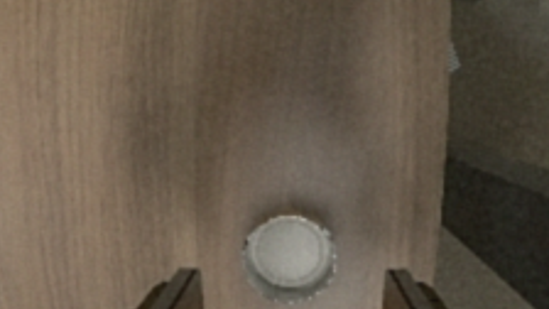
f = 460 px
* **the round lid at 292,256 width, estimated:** 40 millimetres
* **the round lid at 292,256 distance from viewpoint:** 199 millimetres
